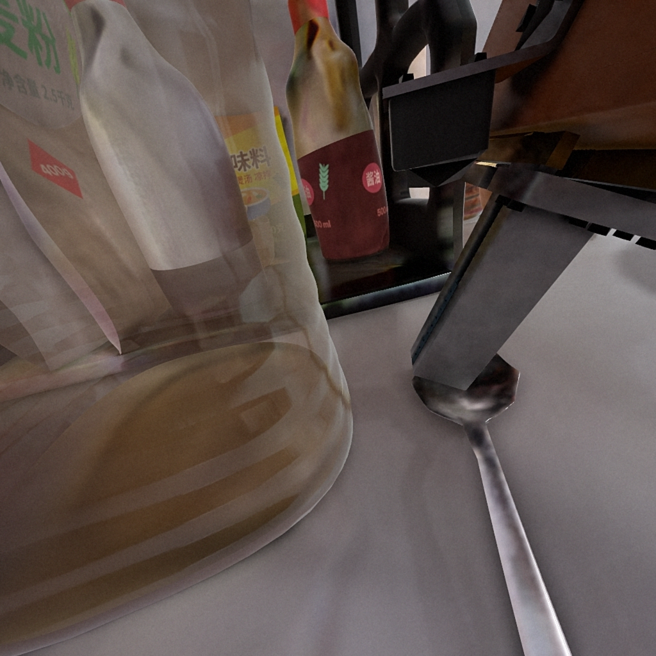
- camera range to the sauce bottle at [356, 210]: 24.9 centimeters
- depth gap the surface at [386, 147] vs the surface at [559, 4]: 20.6 centimeters
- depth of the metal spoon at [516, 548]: 6.7 centimeters
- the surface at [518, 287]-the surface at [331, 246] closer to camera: The surface at [518, 287]
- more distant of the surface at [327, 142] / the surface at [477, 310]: The surface at [327, 142]
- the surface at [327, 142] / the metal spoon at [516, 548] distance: 26.4 centimeters
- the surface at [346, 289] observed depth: 21.3 centimeters
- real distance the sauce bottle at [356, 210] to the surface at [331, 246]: 4.2 centimeters
